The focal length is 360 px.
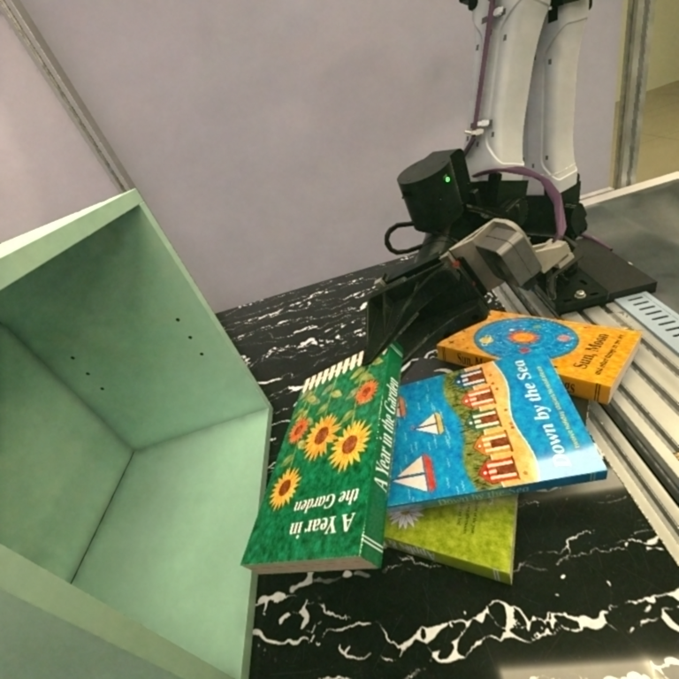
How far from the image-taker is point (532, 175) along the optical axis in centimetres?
34.4

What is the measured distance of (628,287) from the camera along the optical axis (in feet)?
1.672

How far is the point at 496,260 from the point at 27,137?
2.683 feet

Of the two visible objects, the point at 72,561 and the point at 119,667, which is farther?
the point at 72,561

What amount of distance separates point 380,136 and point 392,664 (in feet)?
2.759

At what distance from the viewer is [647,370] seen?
417 millimetres

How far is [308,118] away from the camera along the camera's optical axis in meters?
0.755

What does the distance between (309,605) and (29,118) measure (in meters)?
0.898

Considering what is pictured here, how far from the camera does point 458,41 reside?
2.220 ft

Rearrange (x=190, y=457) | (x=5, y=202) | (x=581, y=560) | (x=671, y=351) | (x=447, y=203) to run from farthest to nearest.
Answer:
(x=5, y=202) → (x=190, y=457) → (x=671, y=351) → (x=447, y=203) → (x=581, y=560)

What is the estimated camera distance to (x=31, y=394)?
0.454 metres

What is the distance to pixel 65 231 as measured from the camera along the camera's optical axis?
27.3 centimetres

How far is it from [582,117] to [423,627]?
0.922 metres

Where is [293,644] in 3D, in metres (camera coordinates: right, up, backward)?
(-0.041, -0.267, -0.318)

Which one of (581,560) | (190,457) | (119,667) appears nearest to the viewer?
(119,667)

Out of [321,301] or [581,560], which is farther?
[321,301]

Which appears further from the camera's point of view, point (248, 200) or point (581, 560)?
point (248, 200)

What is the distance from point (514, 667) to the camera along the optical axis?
262mm

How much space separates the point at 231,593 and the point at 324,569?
0.534 ft

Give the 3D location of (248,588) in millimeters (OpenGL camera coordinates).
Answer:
(-88, -242, -353)

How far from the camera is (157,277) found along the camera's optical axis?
0.433 meters

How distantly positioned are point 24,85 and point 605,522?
107.7 centimetres

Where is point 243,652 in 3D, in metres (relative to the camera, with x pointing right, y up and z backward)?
(-0.083, -0.269, -0.313)
